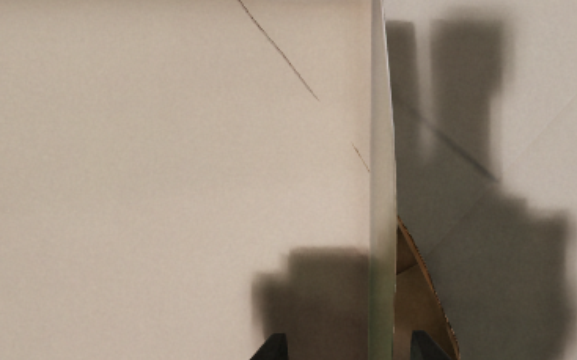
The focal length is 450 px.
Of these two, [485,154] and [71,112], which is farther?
[485,154]

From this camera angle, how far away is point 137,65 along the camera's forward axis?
11.6cm

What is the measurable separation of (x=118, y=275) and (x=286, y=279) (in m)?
0.047

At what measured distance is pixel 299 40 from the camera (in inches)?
4.20

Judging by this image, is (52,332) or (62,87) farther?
(52,332)

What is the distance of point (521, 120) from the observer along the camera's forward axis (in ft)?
0.551

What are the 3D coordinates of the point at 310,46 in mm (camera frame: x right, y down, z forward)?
(6, -30, 107)

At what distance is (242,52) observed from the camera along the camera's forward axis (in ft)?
0.362

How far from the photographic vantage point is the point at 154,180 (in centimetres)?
12.3

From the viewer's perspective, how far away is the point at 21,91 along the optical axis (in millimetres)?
123

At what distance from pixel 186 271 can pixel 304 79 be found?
6.2cm

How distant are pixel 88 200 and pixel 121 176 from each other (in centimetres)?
1.2

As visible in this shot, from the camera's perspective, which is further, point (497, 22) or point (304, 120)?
point (497, 22)

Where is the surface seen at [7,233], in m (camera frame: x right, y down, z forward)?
(-0.076, 0.015, 0.136)

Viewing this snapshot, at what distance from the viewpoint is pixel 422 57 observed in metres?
0.169

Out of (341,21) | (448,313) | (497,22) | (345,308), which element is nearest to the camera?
(341,21)

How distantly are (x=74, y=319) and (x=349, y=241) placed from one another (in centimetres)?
8.6

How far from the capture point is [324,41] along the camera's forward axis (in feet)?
0.347

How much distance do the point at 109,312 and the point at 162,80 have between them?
6.9 cm

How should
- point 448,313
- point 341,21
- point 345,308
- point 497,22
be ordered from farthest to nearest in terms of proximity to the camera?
point 448,313 → point 497,22 → point 345,308 → point 341,21

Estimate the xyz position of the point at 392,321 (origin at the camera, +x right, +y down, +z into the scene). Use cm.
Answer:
(2.6, 3.5, 10.6)

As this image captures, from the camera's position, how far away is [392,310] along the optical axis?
4.12 inches
